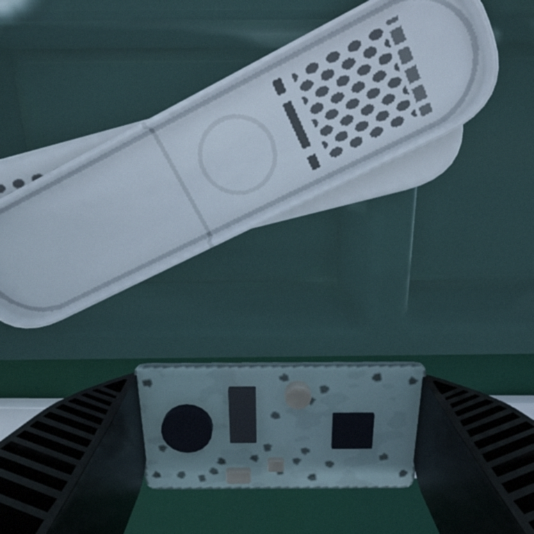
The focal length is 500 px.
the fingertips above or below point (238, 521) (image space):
above
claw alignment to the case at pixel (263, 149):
0.4 centimetres to the left, 5.9 centimetres up
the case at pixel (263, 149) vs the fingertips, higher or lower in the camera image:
higher
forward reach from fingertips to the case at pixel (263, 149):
2.8 centimetres
